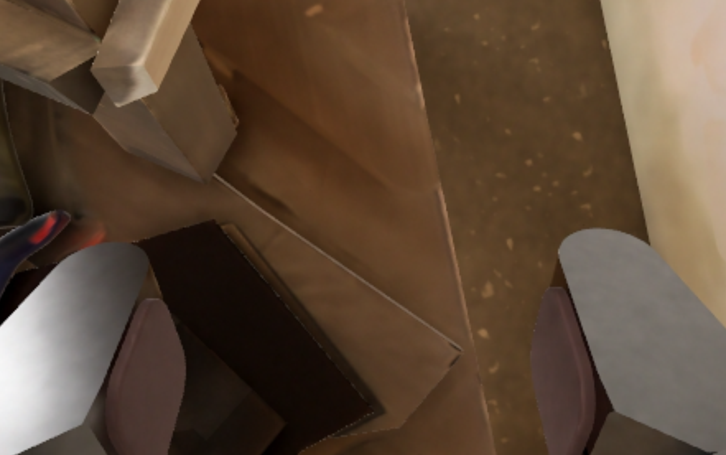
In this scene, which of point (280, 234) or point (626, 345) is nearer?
point (626, 345)

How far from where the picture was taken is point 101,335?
0.350 ft

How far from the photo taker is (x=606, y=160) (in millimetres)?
1237

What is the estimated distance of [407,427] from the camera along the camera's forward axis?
1.090 ft

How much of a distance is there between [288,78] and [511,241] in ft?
3.287

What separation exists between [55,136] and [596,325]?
29.5 centimetres

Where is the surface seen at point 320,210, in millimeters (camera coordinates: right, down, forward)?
(-24, -10, 325)

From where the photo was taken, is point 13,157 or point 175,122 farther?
point 13,157

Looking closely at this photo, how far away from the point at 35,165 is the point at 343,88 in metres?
0.171

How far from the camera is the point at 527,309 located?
1249 millimetres

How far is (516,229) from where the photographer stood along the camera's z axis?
124.6 centimetres

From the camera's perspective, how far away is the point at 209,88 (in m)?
0.245

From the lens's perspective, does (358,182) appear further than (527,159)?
No

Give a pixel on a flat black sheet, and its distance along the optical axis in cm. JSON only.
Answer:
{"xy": [201, 276], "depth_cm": 29.9}

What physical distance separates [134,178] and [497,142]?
1.037 m

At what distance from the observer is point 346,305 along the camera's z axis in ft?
1.014

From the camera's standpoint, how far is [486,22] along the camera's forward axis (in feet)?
4.055

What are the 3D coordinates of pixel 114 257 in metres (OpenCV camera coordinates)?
(-0.054, 0.007, 0.123)
